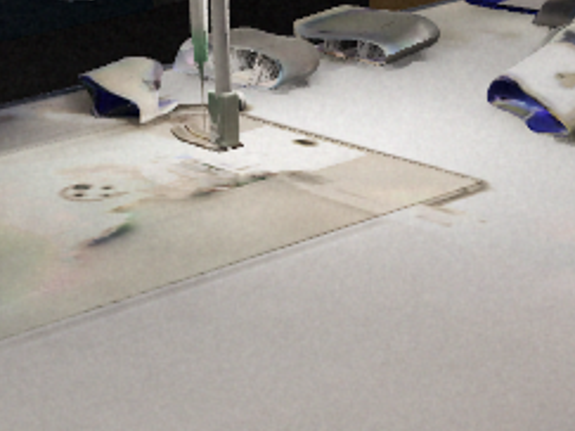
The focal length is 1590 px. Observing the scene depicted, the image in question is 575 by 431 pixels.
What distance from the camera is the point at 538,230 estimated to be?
2.028 ft

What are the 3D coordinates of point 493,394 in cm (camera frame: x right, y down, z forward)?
(6.1, 5.3, 48.4)

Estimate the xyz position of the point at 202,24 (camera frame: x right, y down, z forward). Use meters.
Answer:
(-0.036, -0.081, 0.679)

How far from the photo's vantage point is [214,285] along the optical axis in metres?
0.574

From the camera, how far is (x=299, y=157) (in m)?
0.715

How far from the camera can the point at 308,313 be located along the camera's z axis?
54.7 cm

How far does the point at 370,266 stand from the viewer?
1.928 ft

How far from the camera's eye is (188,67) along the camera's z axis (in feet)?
2.902

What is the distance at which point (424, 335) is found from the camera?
52.7 centimetres

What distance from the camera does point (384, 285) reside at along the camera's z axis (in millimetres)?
569

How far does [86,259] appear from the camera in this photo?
0.601 metres

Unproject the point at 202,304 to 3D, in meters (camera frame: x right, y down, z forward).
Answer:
(-0.030, 0.031, 0.557)
